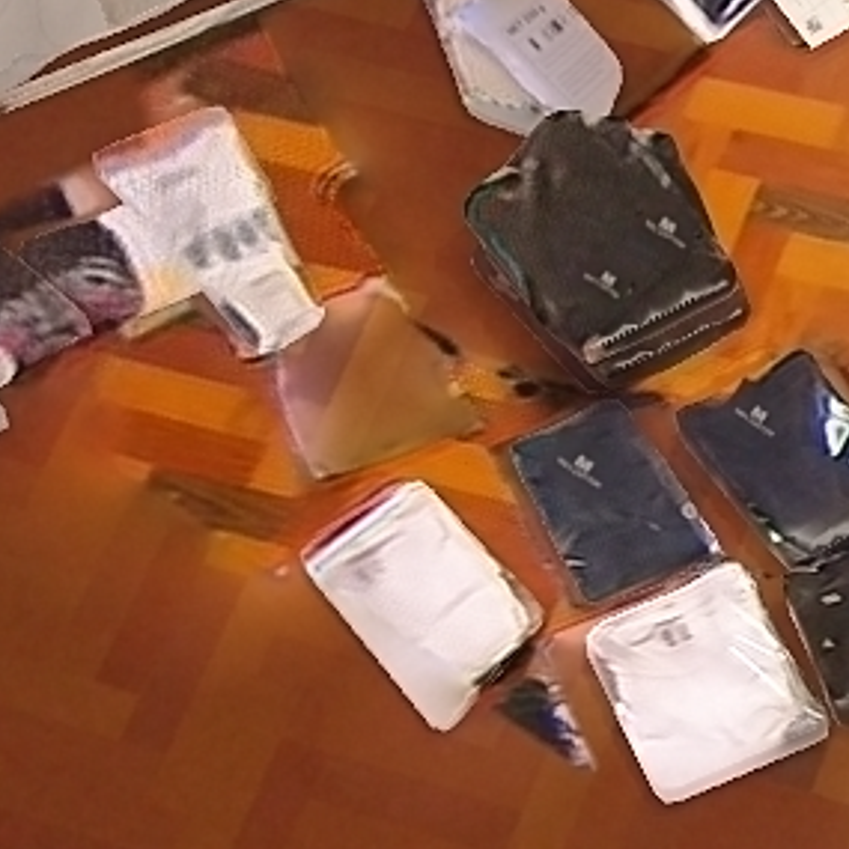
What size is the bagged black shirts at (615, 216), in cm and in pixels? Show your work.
Real span ≈ 27.6 cm
Opposite edges: (506, 272), (693, 178)
Span in pixels = √((693 − 506)² + (272 − 178)²) = 209 px
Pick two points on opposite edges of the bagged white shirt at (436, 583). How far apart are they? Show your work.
Real span ≈ 19.8 cm
Opposite edges: (366, 646), (480, 545)
Span in pixels = √((480 − 366)² + (646 − 545)²) = 152 px
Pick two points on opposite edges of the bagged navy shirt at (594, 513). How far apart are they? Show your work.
Real span ≈ 17.5 cm
Opposite edges: (551, 535), (672, 475)
Span in pixels = √((672 − 551)² + (535 − 475)²) = 135 px
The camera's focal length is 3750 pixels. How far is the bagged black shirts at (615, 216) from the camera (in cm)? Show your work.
Depth = focal length × real span / span in pixels = 3750 × 27.6 / 209 = 495.2 cm
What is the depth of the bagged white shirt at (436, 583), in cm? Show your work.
Depth = focal length × real span / span in pixels = 3750 × 19.8 / 152 = 488.5 cm
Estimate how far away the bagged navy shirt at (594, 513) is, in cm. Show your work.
Depth = focal length × real span / span in pixels = 3750 × 17.5 / 135 = 486.1 cm
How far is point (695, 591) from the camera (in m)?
4.678
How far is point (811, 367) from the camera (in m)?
4.800
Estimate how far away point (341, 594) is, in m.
4.769
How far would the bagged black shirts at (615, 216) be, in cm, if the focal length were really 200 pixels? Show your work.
Depth = focal length × real span / span in pixels = 200 × 27.6 / 209 = 26.4 cm
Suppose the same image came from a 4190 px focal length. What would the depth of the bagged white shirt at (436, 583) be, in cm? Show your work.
Depth = focal length × real span / span in pixels = 4190 × 19.8 / 152 = 545.8 cm
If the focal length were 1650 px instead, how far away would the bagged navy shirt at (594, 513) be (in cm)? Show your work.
Depth = focal length × real span / span in pixels = 1650 × 17.5 / 135 = 213.9 cm
